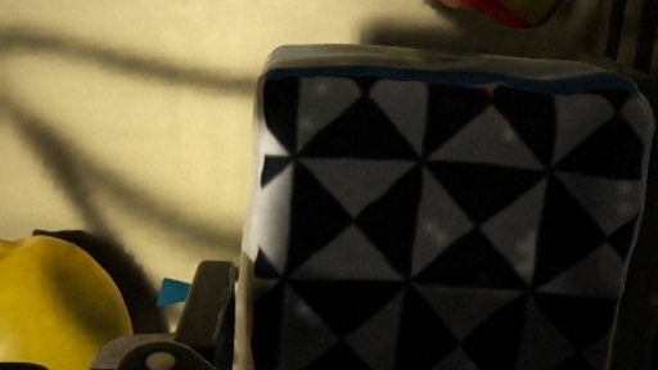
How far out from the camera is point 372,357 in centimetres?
16.2

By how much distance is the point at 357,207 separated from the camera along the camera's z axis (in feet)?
0.501

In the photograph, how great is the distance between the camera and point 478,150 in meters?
0.151

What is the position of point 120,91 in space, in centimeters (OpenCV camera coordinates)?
(-6.0, -2.7, 22.5)

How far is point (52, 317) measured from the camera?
0.655 ft

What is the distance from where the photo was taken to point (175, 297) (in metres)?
0.215

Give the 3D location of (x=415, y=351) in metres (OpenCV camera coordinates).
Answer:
(0.018, 0.034, 0.162)

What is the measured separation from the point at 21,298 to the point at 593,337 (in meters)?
0.137

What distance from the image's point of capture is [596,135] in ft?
0.493

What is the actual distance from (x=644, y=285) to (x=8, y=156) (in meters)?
0.178

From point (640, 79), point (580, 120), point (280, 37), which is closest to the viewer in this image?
point (580, 120)

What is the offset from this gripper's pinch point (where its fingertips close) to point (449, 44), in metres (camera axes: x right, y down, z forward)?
(0.010, -0.061, 0.052)

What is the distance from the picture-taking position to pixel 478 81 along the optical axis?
0.152m

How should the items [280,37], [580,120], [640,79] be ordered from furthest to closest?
[280,37]
[640,79]
[580,120]

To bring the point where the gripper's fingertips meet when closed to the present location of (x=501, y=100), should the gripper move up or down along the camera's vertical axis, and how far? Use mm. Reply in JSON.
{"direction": "up", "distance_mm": 37}

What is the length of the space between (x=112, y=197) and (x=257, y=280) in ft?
0.306

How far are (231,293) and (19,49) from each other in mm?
122

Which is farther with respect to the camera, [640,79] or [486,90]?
[640,79]

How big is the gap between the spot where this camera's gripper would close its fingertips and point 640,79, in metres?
0.065

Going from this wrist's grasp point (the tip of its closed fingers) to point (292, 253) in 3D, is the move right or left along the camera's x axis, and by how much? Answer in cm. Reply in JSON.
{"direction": "left", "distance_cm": 3.1}

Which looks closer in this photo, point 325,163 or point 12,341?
point 325,163

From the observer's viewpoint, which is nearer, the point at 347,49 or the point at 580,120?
the point at 580,120

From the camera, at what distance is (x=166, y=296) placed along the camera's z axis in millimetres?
214

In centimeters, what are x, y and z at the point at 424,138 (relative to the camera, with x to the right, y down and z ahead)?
(1.8, -0.9, 15.0)

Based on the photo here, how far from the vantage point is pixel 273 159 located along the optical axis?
151mm

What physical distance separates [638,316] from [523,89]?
0.078 m

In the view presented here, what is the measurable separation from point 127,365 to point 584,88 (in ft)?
0.323
